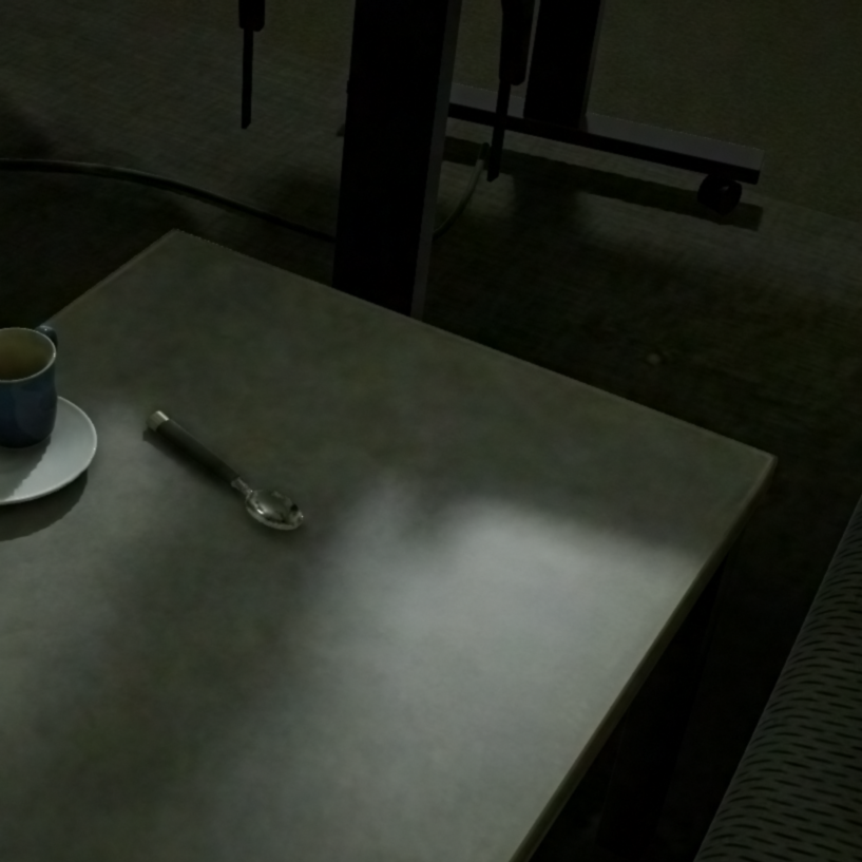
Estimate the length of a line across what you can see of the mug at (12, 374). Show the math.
Physical size ≈ 8.7 cm
Opposite edges: (9, 328), (19, 448)
Apparent size = √((19 − 9)² + (448 − 328)²) = 120 px
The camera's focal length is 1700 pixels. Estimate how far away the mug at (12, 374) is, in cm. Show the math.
Distance = focal length × physical size / apparent size = 1700 × 8.7 / 120 = 123.2 cm
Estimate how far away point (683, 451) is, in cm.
129.1
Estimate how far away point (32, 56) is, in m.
2.72
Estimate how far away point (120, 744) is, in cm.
102.7
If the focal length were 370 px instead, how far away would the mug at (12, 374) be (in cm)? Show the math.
Distance = focal length × physical size / apparent size = 370 × 8.7 / 120 = 26.8 cm
